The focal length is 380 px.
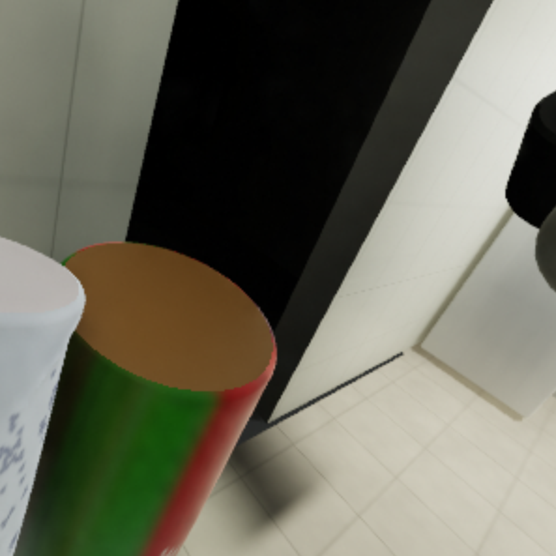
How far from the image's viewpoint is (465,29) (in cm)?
108.9

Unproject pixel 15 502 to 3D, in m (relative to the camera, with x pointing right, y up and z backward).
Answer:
(-0.064, -0.053, -0.076)

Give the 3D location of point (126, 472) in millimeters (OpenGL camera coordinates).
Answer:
(-40, -46, -83)

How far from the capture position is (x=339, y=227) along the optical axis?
1.345m

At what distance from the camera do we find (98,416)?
0.076 metres

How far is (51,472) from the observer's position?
84mm

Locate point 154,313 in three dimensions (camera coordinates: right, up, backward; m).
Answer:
(-0.037, -0.009, -0.095)

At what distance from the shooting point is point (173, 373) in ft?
0.266

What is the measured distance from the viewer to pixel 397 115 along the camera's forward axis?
1.202 metres

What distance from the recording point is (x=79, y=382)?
74 millimetres

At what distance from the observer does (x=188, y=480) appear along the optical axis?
0.311ft

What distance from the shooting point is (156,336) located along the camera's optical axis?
0.289ft
